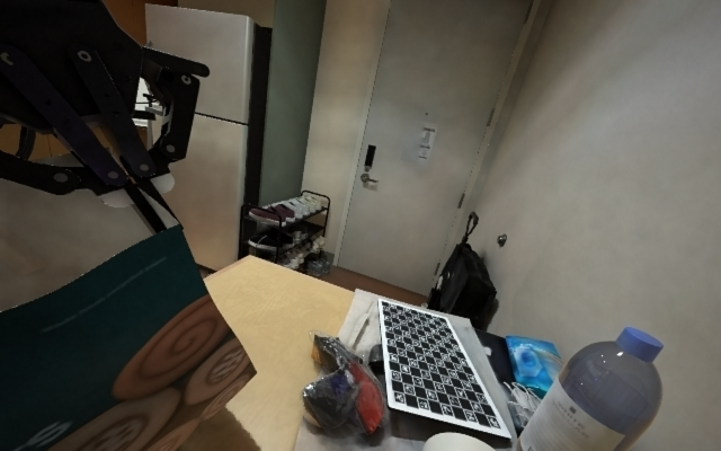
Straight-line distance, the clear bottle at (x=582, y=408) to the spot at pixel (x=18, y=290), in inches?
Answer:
21.5
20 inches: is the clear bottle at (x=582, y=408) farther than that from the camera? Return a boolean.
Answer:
False
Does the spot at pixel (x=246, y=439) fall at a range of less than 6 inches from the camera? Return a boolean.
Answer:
False
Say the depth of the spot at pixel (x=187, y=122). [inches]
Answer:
6.3
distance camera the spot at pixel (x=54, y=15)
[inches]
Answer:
4.6
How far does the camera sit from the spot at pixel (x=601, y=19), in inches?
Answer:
34.2
